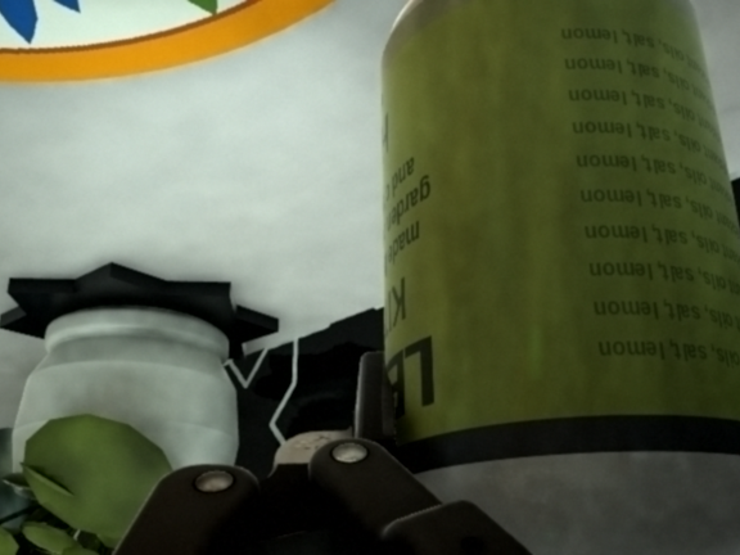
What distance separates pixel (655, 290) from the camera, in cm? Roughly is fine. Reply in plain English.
I'd say 12 cm.

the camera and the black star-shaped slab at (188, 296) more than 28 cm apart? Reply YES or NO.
YES

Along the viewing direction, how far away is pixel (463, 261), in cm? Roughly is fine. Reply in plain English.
Roughly 13 cm.

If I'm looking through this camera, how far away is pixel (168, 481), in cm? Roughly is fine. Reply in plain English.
Close to 11 cm.

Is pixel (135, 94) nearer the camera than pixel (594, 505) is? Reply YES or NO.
NO

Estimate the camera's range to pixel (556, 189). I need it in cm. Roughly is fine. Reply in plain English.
That's 13 cm.

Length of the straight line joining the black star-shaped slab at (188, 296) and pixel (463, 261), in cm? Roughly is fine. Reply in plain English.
33 cm

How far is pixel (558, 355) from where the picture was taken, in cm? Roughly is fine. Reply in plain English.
I'd estimate 12 cm.

